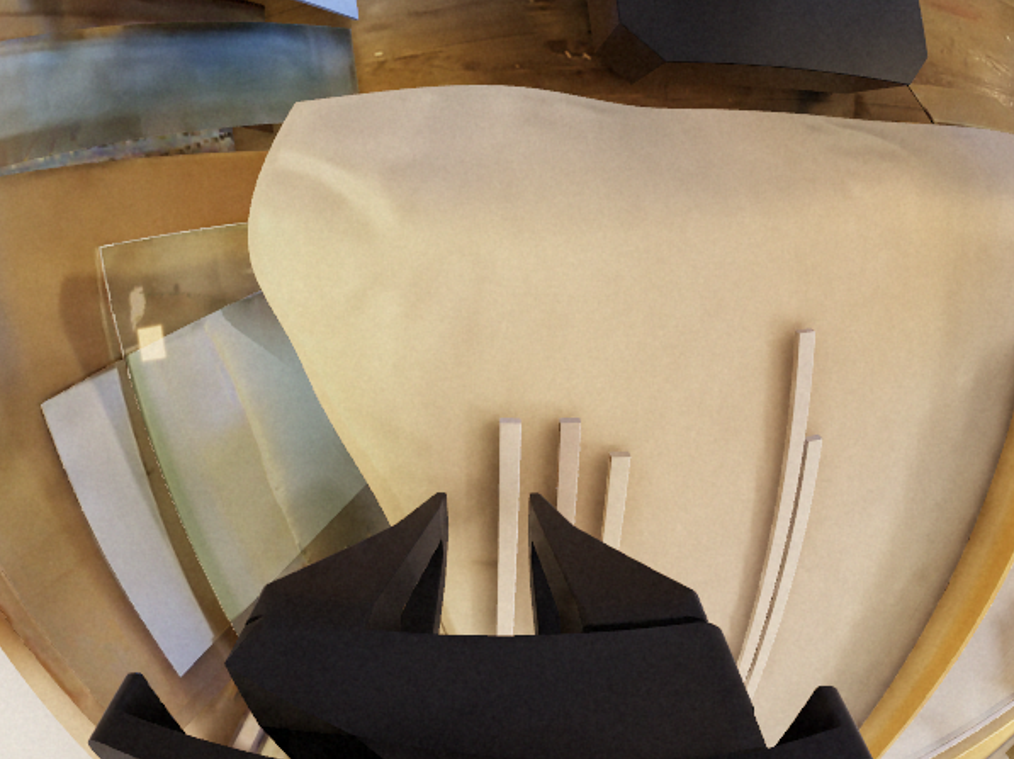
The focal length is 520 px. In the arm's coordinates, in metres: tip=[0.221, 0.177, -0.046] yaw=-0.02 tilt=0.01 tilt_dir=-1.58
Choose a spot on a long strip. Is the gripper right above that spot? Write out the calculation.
Long strip: pixel (805, 347)
Spot straight below the gripper: (488, 489)
Offset right in the picture ≈ 0.093 m
Offset up in the picture ≈ 0.047 m
Picture right, in the arm's axes = (cos(yaw), sin(yaw)) = (cos(-0.02), sin(-0.02)) = (1.000, -0.020)
Picture up, in the arm's axes = (-sin(yaw), cos(yaw)) = (0.020, 1.000)
Move = offset right × picture right + offset up × picture up = 0.093 × (1.000, -0.020) + 0.047 × (0.020, 1.000) = (0.094, 0.045) m
New position = tip + move = (0.221, 0.177) + (0.094, 0.045) = (0.315, 0.222) m
Length of the move = √(0.094² + 0.045²) = 0.104 m
Lined up (within 0.02 m)? 0.104 ≥ 0.02, so no
